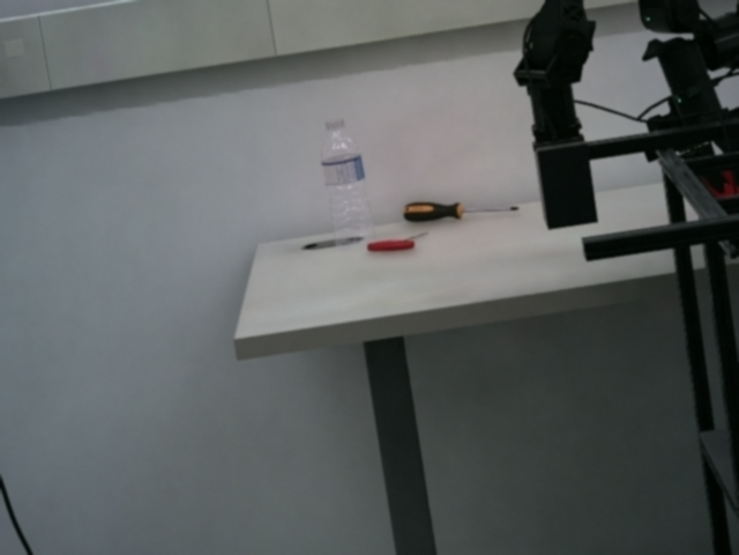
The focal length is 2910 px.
From the clear water bottle at (337, 163), how far is pixel (404, 146), in m? Answer in a sentence.
Answer: It's about 0.25 metres.
Estimate how far from the lens the clear water bottle at (337, 163) is. (Unit: m) Tell me briefly.
Answer: Roughly 4.46 metres from the viewpoint.
How far is pixel (58, 176) from where the picture was taken, in m? Tell me briefly.
Answer: Depth: 4.69 metres.
Distance of pixel (43, 291) relative to pixel (247, 493), in m? Answer in a sentence.
Answer: It comes to 0.47 metres.
Pixel (43, 291): more than 3 metres from the lens or not?
Answer: yes
How far away does pixel (247, 493) sit from the point where this was shot, in m? Answer in a sentence.
Answer: Its depth is about 4.78 metres.
